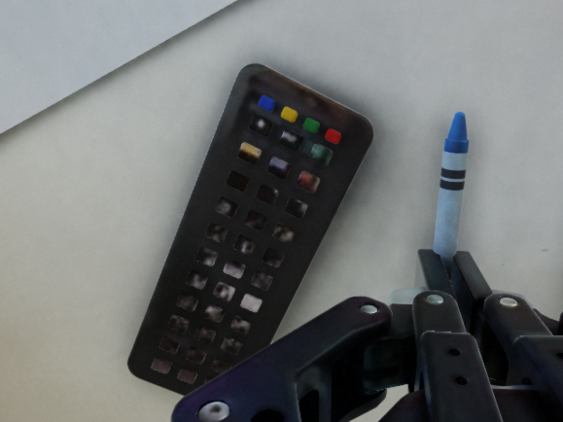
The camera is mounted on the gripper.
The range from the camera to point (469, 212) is 176 mm.
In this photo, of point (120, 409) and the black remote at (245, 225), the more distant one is point (120, 409).
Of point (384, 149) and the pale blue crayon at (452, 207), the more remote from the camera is point (384, 149).
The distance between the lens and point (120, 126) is 189 mm.
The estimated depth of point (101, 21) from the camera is 175 mm.
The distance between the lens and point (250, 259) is 177 mm.
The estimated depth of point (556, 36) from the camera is 151 mm.
